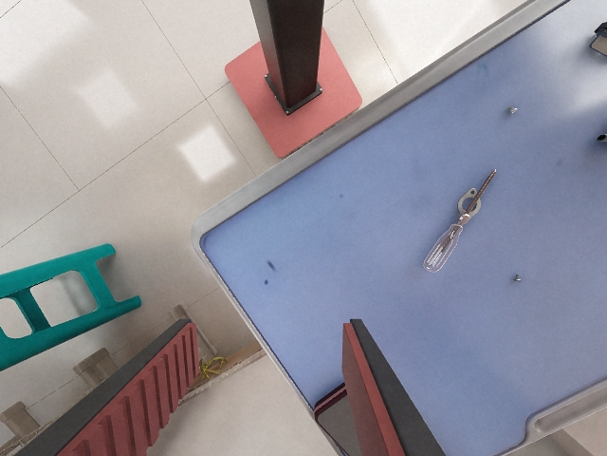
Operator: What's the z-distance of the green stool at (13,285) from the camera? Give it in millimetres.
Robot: 625 mm
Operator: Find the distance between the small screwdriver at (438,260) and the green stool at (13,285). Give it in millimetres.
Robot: 1240 mm
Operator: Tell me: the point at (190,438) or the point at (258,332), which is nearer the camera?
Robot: The point at (258,332)
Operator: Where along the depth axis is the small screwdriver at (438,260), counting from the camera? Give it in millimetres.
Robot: 160 mm
